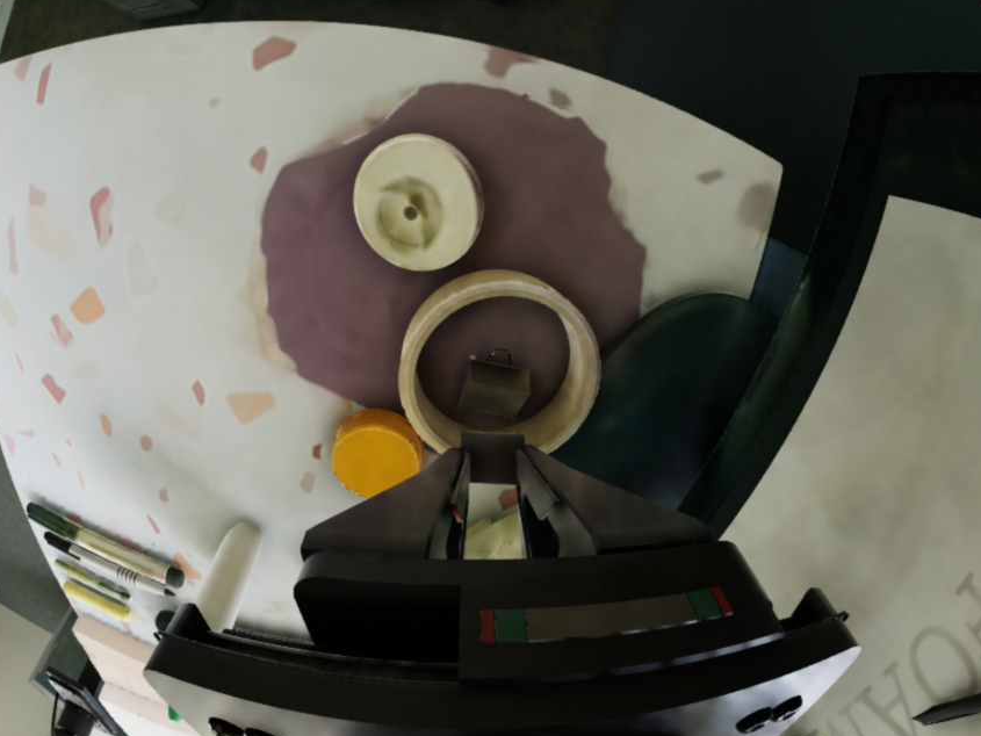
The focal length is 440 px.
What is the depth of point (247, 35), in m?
0.132
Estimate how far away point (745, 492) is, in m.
0.153
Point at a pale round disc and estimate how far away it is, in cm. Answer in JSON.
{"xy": [416, 217], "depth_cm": 15.8}
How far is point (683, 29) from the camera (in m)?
0.414
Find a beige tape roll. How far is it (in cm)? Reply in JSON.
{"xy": [546, 432], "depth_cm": 20.2}
